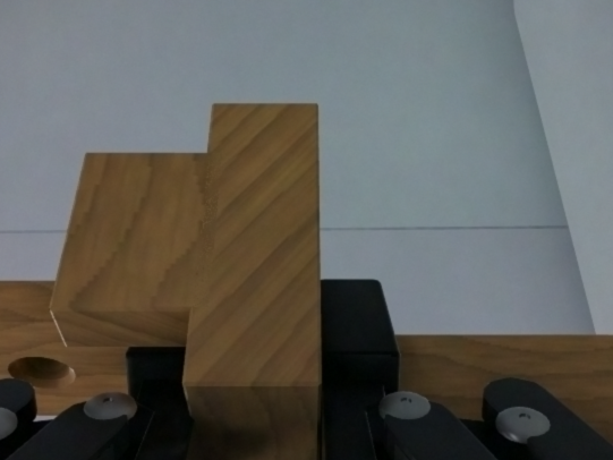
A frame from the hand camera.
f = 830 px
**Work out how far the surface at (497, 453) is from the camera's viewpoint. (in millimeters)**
Close to 72 mm.

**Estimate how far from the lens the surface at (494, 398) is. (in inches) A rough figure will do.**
Approximately 3 in.

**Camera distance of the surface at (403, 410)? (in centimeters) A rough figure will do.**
Estimated at 7 cm.

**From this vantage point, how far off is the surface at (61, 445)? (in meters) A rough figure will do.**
Somewhere near 0.07 m.

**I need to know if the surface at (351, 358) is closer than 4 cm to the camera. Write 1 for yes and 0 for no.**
0

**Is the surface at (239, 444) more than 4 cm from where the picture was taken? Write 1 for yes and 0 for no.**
1

